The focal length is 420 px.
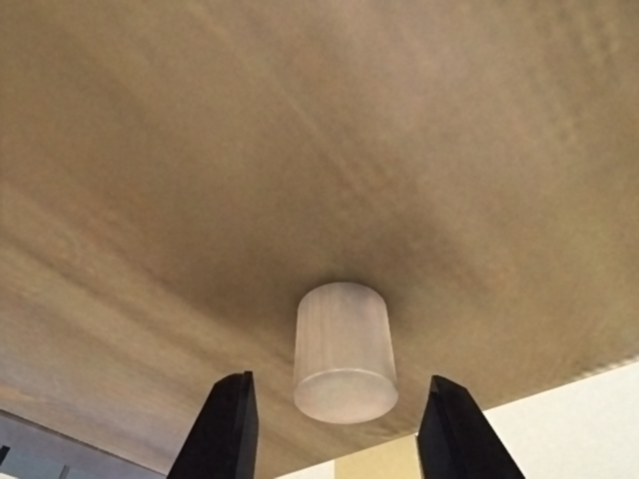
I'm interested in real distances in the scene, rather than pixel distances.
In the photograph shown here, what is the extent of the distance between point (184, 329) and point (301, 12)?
0.358ft

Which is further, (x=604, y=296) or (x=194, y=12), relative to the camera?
(x=604, y=296)

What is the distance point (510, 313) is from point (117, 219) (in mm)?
125

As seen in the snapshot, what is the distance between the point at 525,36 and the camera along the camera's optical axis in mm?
84

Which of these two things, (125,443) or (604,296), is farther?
(125,443)

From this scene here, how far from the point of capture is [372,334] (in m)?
0.12

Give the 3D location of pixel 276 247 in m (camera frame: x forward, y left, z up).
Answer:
(0.122, 0.013, -0.002)

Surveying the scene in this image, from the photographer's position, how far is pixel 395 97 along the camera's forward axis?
0.303 feet

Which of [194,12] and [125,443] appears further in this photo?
[125,443]

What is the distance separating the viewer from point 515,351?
0.503 ft

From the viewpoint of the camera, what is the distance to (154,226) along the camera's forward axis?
0.12 metres

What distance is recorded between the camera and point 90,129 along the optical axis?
0.322 feet

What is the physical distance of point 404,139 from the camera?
0.10 m

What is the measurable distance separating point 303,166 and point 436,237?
0.04 m

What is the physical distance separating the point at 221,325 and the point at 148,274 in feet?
0.10

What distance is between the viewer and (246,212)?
11.3cm

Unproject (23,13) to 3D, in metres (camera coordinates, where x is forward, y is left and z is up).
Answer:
(0.082, 0.058, 0.044)

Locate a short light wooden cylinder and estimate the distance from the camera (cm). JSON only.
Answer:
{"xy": [358, 344], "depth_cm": 11.2}
